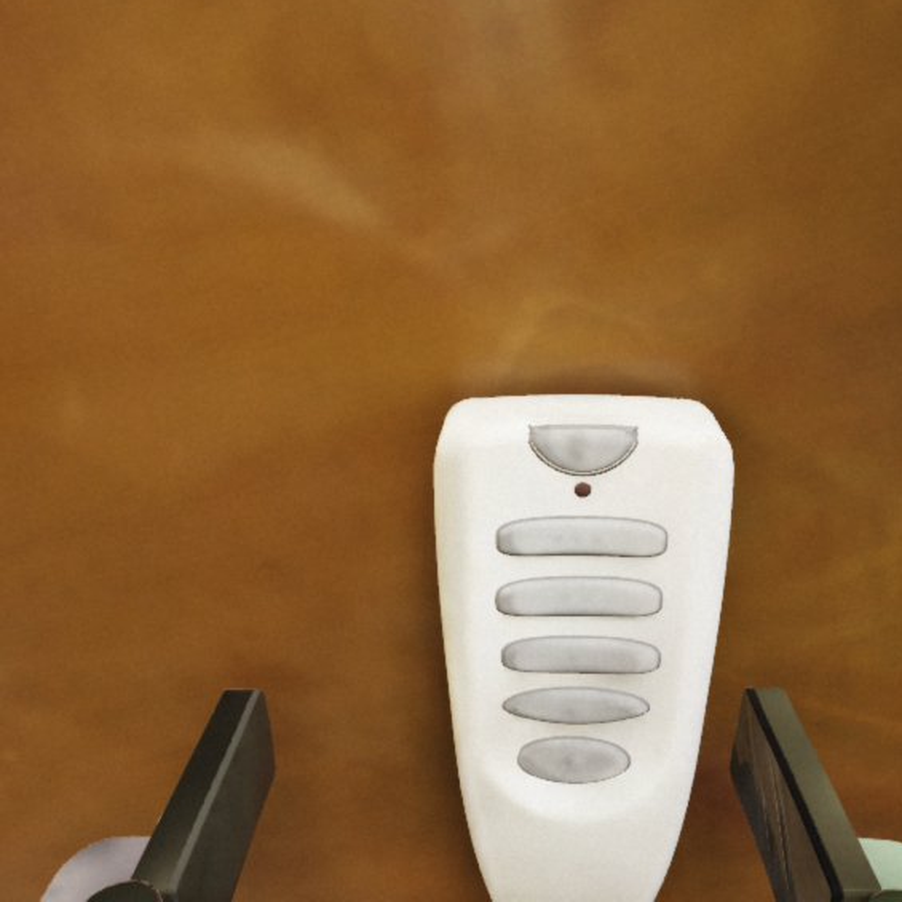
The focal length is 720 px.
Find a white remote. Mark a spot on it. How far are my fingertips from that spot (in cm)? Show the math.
Where the fingertips would meet: at (510, 674), depth ≈ 14.5 cm
White remote: at (524, 522), depth ≈ 11.8 cm
Ahead = object depth − fingertip depth = 11.8 − 14.5 = -2.7 cm
Right of the fingertips ≈ 0.2 cm
Down from the fingertips ≈ -3.6 cm
Distance = √(ahead² + right² + down²) = √((-2.7)² + 0.2² + (-3.6)²) = 4.5 cm
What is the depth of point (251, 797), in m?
0.123
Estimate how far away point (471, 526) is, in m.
0.118
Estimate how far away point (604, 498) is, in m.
0.117
